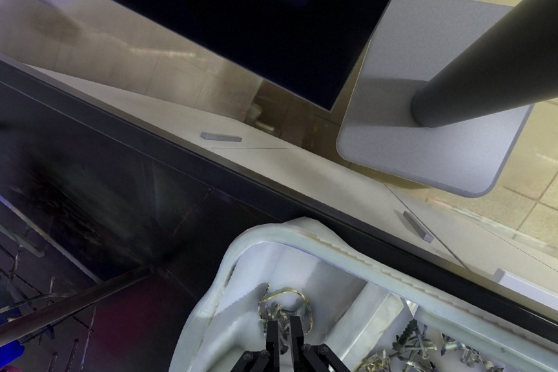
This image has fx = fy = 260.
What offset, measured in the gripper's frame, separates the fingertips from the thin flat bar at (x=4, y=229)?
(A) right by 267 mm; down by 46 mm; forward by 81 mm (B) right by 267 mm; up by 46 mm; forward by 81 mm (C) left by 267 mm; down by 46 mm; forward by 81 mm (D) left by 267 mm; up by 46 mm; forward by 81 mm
(D) left by 267 mm; up by 46 mm; forward by 81 mm
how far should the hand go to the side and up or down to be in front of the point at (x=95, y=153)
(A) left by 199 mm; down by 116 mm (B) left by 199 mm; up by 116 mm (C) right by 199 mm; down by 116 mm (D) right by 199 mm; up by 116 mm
(B) left by 199 mm; up by 116 mm
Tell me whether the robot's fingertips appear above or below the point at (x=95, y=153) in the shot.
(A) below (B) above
(A) below
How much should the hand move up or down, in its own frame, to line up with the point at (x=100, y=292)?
up by 4 mm
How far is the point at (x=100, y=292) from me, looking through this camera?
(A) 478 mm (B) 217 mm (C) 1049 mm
(B) 217 mm
